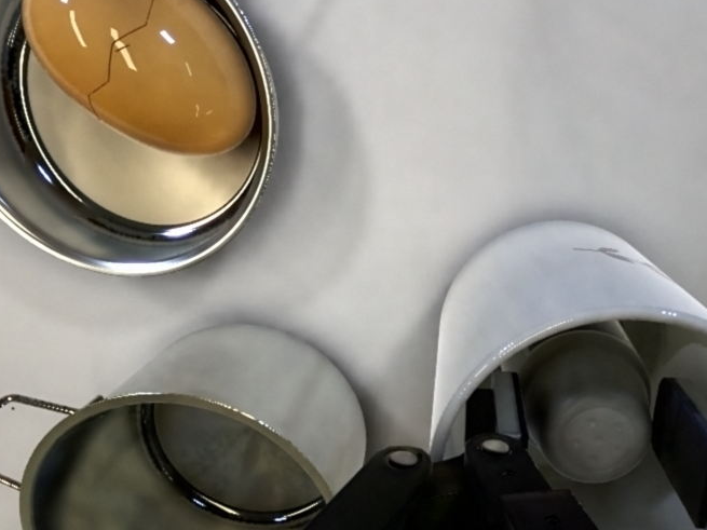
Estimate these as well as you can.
Out of the brown egg at 185,65 and point 500,436, which one is the farther away?

The brown egg at 185,65 is farther.

Give me the depth of point 145,126.

182 millimetres, roughly.

Between the steel pot at 200,424 and point 152,34, which is at greater depth?

I'd go with the steel pot at 200,424.

Give me the depth of point 636,208.

203 millimetres.

